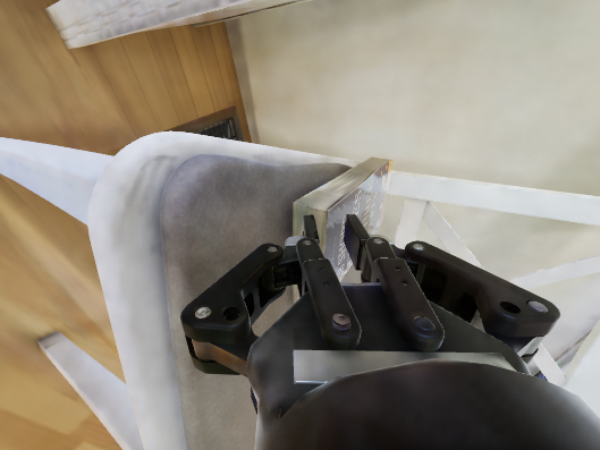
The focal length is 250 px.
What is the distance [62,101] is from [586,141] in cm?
86.5

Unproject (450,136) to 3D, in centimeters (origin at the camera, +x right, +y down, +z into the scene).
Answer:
(30.0, -17.4, 52.1)

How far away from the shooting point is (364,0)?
0.482m

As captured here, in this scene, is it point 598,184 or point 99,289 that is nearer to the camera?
point 598,184

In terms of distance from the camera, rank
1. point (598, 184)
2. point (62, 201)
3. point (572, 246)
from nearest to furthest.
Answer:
point (62, 201)
point (598, 184)
point (572, 246)

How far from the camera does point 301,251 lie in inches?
4.70

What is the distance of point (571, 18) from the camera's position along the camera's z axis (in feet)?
1.230

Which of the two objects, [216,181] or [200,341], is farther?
[216,181]

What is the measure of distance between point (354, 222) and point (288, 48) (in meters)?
0.599

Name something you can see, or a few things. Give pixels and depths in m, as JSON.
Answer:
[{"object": "white chair", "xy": [82, 180], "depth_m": 0.148}]

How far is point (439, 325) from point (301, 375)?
4.4cm

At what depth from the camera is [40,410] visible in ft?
1.543

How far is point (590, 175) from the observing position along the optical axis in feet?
1.457

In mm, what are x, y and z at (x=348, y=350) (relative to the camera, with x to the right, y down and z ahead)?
(14, 37, 69)

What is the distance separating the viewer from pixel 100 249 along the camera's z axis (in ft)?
0.352

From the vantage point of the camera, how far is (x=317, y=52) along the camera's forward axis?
57.0cm

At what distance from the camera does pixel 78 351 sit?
427 mm

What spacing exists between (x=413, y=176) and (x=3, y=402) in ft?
2.736
